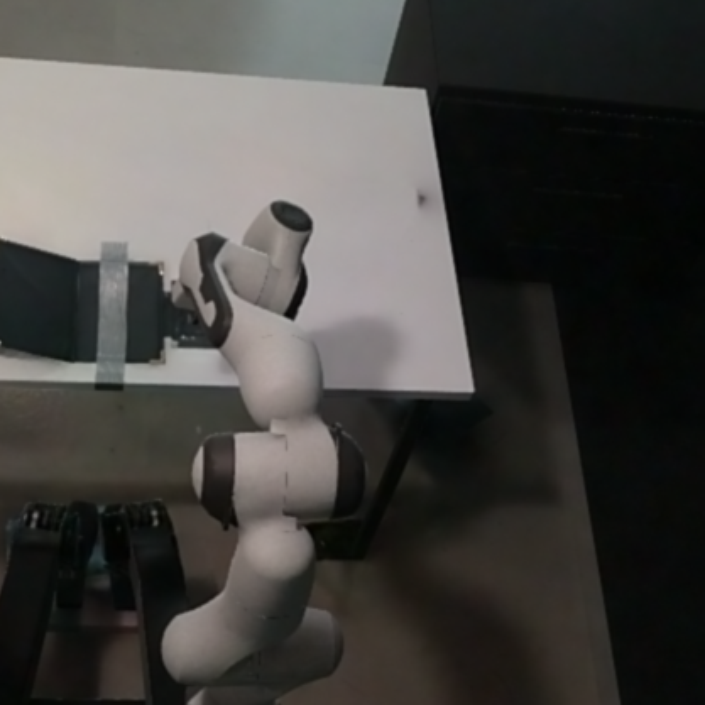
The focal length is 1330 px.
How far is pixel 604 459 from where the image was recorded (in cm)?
334.3

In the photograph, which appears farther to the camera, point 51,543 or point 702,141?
point 702,141

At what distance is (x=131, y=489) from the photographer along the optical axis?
3059mm

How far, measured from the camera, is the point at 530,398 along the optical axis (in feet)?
11.22

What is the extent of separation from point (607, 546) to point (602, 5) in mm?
1305

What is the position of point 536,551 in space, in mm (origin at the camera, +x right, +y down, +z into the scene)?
(441, 476, 3157)

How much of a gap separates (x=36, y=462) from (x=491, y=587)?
1091 mm

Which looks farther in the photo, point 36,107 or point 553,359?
point 553,359

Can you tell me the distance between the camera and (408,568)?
3068 millimetres

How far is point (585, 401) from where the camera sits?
3.44 m

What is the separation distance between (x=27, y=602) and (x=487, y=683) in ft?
3.72

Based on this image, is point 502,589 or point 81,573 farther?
point 502,589

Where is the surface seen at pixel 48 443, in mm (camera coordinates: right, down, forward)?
(-706, 212, 3090)

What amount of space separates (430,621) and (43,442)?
3.235 ft

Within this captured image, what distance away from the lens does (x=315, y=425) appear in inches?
65.57

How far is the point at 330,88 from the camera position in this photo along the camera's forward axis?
2.86 m

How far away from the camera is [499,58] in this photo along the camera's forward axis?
10.189 ft
